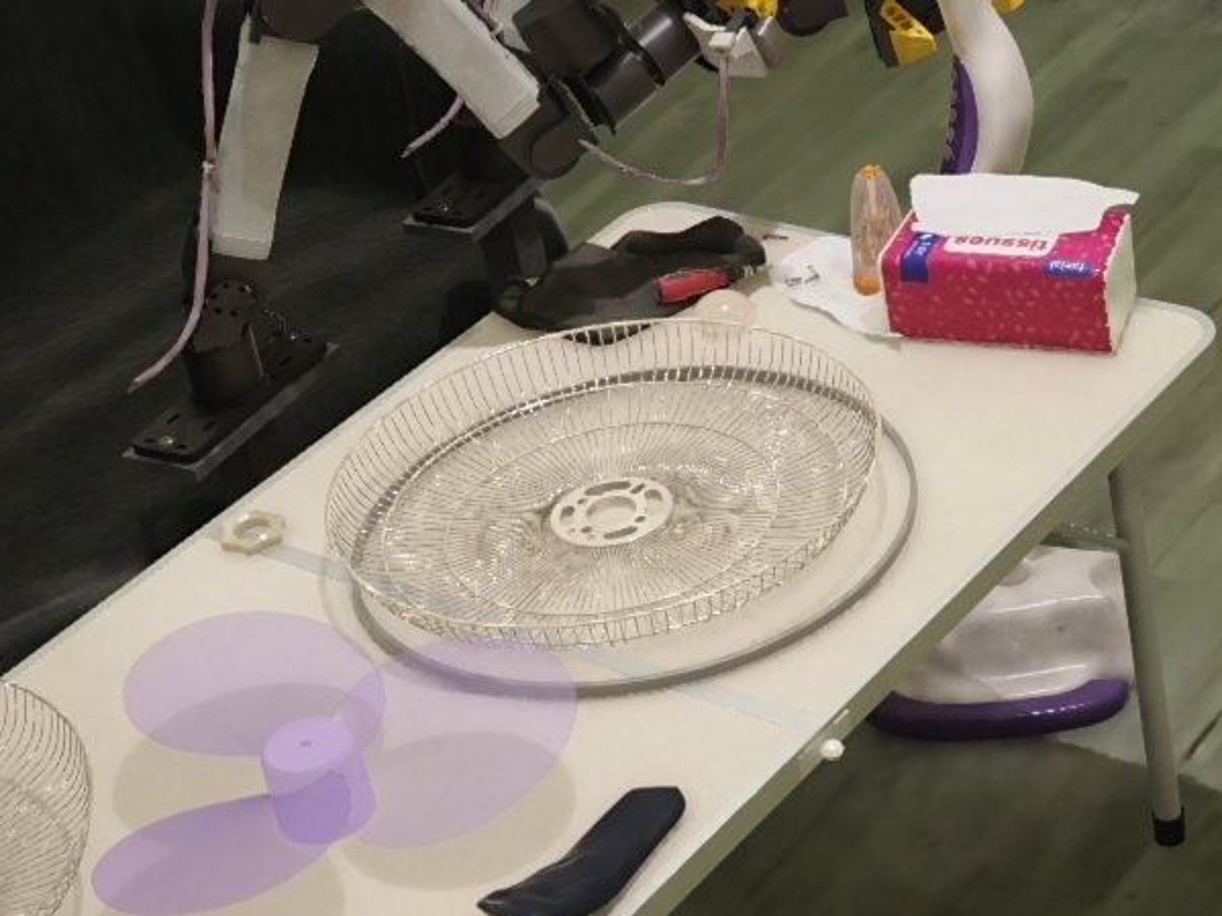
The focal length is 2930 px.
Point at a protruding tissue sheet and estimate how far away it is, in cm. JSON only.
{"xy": [1065, 209], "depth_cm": 241.0}
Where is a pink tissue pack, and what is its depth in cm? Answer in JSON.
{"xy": [1076, 296], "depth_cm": 237.3}
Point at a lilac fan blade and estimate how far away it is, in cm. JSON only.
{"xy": [492, 694], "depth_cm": 203.0}
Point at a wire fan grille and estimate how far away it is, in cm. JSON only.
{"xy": [90, 784], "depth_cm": 200.1}
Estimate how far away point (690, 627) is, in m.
2.170
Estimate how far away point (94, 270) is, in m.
3.160
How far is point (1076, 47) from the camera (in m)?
4.138
